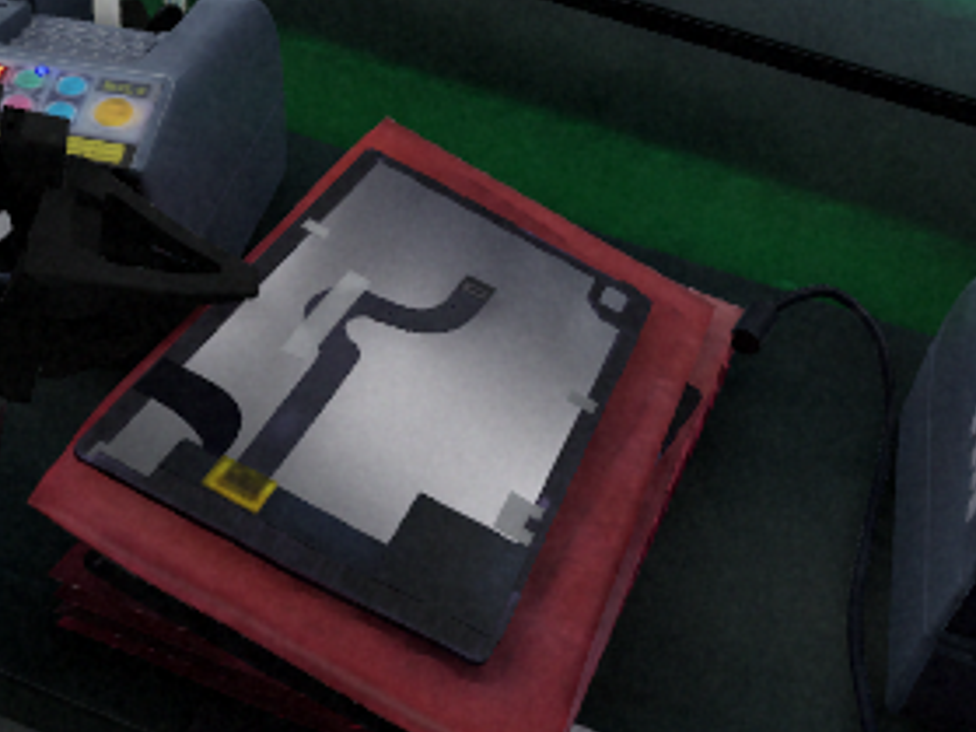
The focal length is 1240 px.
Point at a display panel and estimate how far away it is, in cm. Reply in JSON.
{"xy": [418, 492], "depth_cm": 44.9}
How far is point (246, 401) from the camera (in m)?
0.45
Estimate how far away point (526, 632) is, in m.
0.44
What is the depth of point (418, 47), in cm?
89.1
